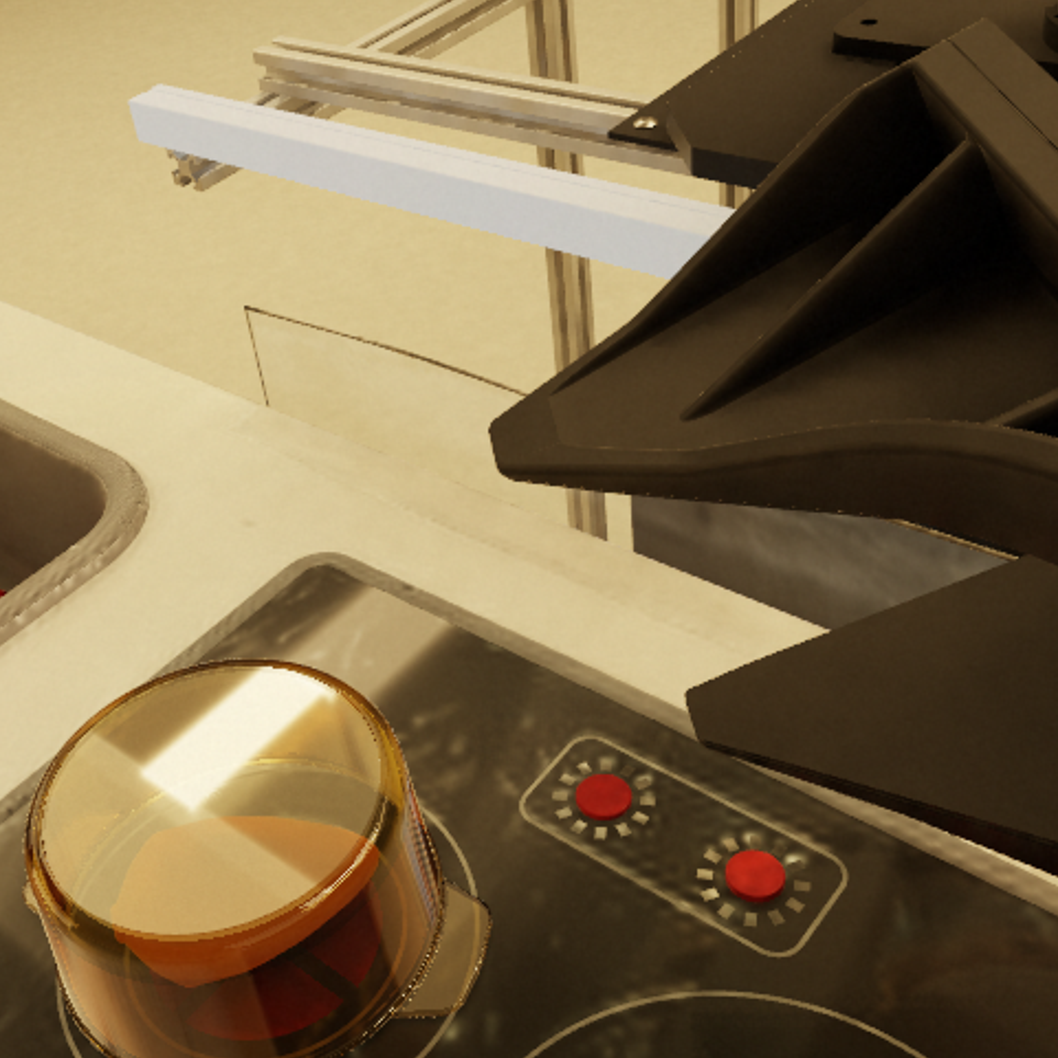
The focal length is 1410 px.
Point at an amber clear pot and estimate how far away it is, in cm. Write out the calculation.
Position in the image: (179, 854)
Opposite edges: (53, 951), (415, 798)
Apparent span = √((415 − 53)² + (951 − 798)²) = 393 px
Real span ≈ 7.5 cm
Distance from the camera = focal length × real span ÷ apparent span = 1410 × 7.5 ÷ 393 = 26.9 cm
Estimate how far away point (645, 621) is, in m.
0.360
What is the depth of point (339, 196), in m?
2.179
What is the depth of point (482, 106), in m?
0.584
